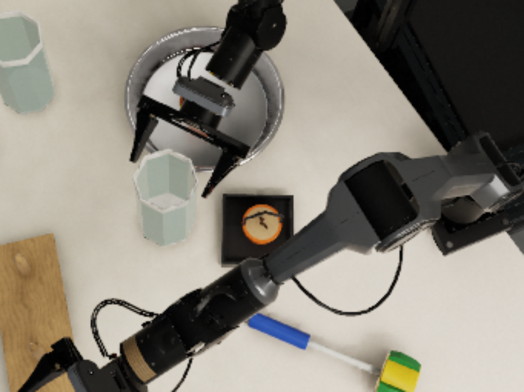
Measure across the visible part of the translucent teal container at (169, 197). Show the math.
True span ≈ 7.7 cm
Opposite edges: (136, 202), (196, 193)
Span in pixels = √((196 - 136)² + (202 - 193)²) = 61 px
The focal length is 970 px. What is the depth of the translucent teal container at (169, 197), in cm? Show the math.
Distance = focal length × true span / span in pixels = 970 × 7.7 / 61 = 122.4 cm
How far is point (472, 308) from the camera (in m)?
1.40
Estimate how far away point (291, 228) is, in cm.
140.7
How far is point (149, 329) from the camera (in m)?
1.11
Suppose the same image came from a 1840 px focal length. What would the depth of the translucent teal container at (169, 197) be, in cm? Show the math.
Distance = focal length × true span / span in pixels = 1840 × 7.7 / 61 = 232.3 cm
